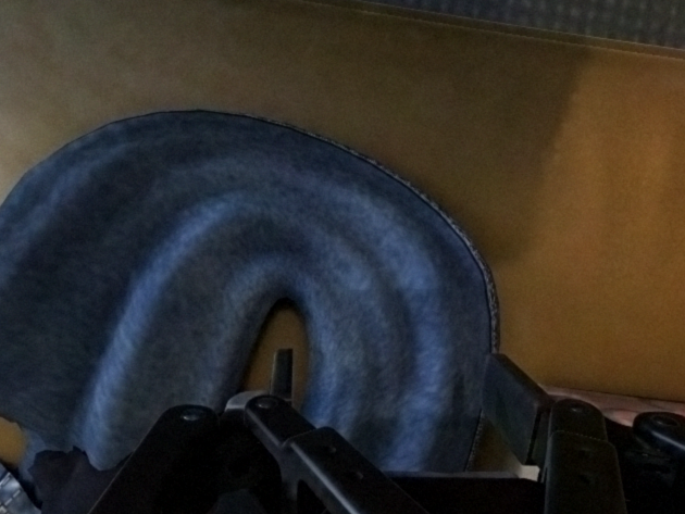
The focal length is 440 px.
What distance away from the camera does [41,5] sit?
234mm

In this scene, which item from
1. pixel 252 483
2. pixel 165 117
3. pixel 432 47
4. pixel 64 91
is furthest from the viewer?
pixel 432 47

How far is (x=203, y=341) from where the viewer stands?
19.2 centimetres

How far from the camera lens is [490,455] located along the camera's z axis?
22.7cm

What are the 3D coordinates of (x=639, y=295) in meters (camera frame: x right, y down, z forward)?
(0.165, 0.024, 0.263)

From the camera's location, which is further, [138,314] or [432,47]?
[432,47]

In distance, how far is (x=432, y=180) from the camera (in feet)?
0.825

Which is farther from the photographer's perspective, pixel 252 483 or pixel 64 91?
pixel 64 91

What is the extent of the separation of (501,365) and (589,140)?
174mm

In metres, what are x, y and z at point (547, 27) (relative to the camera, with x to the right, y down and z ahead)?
(0.302, -0.336, 0.743)

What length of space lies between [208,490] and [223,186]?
138 millimetres

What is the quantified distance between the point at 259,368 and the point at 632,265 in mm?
216

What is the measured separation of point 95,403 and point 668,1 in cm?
94.8

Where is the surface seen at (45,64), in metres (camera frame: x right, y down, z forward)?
(-0.156, -0.098, 0.231)

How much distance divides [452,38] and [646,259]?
16.3 centimetres

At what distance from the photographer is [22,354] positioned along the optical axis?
176 millimetres

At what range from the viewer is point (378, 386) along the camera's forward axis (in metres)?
0.198

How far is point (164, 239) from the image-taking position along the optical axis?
19.4cm

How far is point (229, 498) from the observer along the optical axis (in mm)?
164

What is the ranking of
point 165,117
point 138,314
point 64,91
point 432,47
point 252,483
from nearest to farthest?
1. point 252,483
2. point 138,314
3. point 165,117
4. point 64,91
5. point 432,47

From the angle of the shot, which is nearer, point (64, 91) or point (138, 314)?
point (138, 314)

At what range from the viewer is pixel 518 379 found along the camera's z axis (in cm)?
13.8
